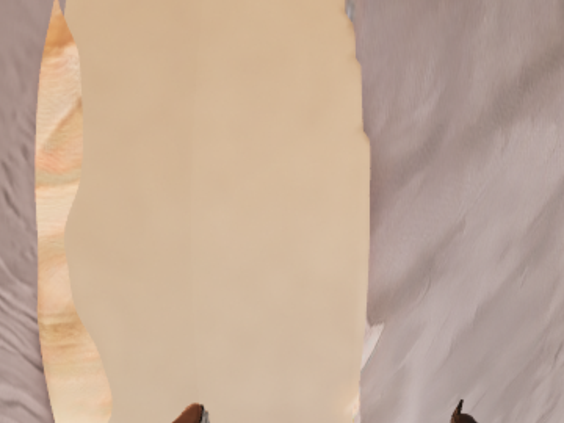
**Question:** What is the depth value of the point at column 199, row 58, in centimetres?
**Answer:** 20.9 centimetres.

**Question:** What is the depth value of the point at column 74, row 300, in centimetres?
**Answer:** 20.6 centimetres.

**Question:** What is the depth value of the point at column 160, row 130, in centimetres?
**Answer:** 20.8 centimetres.

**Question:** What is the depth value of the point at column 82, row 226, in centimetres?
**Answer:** 20.5 centimetres.

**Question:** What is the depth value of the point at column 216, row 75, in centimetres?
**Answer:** 21.2 centimetres.

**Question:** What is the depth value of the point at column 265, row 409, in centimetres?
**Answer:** 23.2 centimetres.

